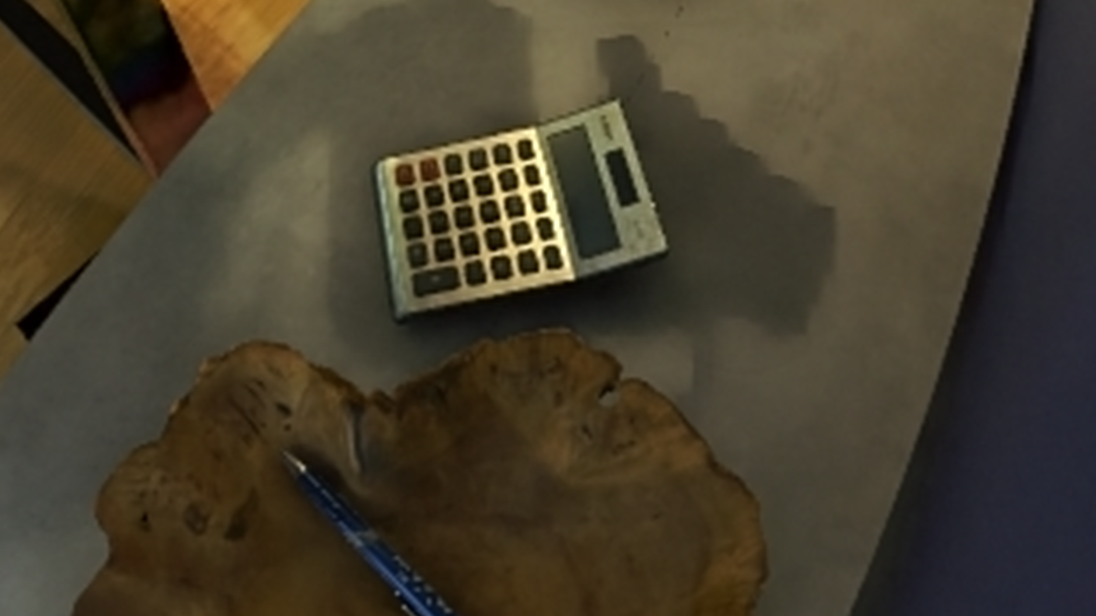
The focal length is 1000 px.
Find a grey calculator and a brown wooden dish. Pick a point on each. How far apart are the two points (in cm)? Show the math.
Grey calculator: pixel (523, 183), depth: about 53.6 cm
Brown wooden dish: pixel (618, 540), depth: about 41.9 cm
Offset across the image: about 16.4 cm
Depth offset = 53.6 - 41.9 = 11.7 cm
Total distance = sqrt(offset across the image^2 + depth offset^2) = sqrt(16.4^2 + 11.7^2) = 20.1 cm
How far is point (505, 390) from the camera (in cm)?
44.8
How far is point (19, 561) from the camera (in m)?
0.46
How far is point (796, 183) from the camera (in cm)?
53.8
